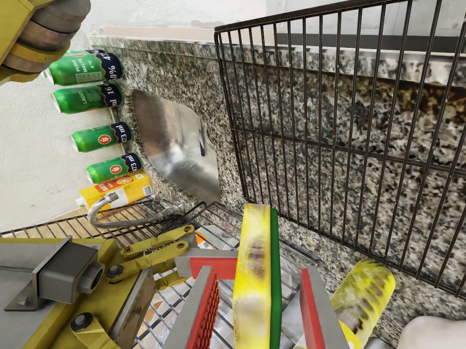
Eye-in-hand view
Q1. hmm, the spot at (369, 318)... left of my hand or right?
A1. Easy: right.

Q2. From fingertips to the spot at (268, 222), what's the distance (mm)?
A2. It measures 35 millimetres.

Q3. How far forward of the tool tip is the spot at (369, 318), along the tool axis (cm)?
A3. Looks like 11.5 centimetres.

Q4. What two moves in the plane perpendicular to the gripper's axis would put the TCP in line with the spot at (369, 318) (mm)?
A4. Shift 124 millimetres to the right and 156 millimetres down.

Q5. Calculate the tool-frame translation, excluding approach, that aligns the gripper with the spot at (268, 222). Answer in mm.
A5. The sideways and vertical offset from the gripper's axis to the spot at (268, 222) is 4 millimetres to the right and 22 millimetres up.

